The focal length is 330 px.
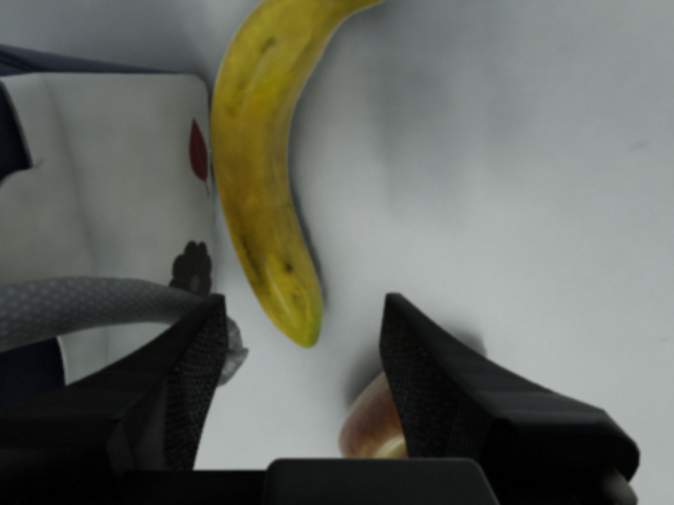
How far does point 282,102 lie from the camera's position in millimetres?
152

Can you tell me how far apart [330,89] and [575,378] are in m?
0.21

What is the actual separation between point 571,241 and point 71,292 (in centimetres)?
20.3

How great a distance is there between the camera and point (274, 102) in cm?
14.8

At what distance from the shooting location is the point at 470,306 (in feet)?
0.64

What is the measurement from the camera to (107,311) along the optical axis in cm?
8.4

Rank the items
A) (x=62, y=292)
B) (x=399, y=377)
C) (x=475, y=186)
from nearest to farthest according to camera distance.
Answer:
(x=62, y=292) → (x=399, y=377) → (x=475, y=186)

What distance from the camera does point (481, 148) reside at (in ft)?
0.54

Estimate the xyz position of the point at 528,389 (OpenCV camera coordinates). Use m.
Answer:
(0.037, 0.027, 0.067)

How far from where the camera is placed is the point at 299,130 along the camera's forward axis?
0.18m

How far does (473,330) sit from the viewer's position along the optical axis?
201mm

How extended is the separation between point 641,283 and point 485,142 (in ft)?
0.33

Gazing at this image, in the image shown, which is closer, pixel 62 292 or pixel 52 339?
pixel 62 292

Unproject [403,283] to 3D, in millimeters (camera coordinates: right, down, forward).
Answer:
(39, 19, 201)

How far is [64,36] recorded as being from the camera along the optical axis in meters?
0.19

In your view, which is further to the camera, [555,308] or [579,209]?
[555,308]

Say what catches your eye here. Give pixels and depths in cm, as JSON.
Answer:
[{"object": "yellow banana", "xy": [290, 30], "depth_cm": 13.0}]

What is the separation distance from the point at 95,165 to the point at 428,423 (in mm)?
149
